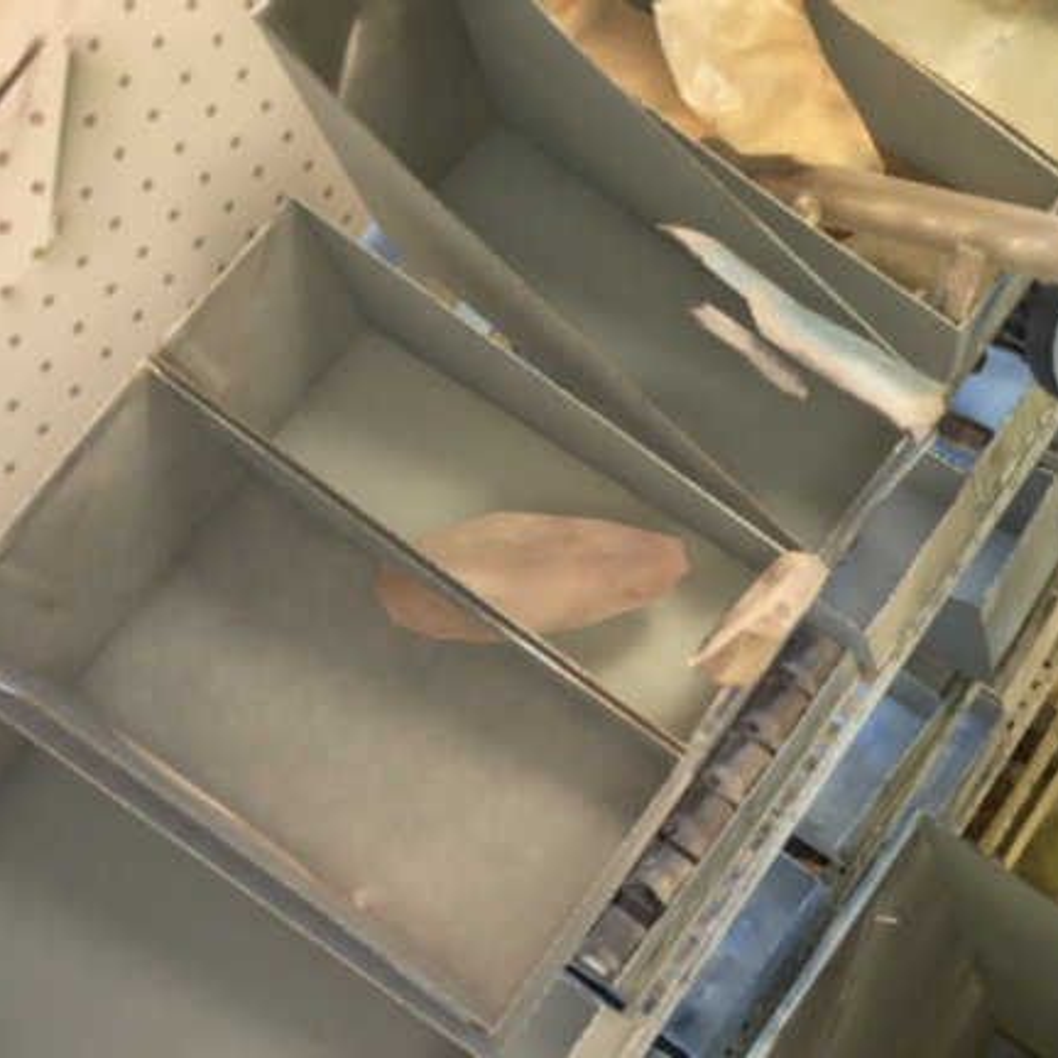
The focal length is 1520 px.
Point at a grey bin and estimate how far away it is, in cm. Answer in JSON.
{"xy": [226, 564], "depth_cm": 79.9}
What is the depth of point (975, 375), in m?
1.093
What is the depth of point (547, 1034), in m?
0.987
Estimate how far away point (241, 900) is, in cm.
74.0
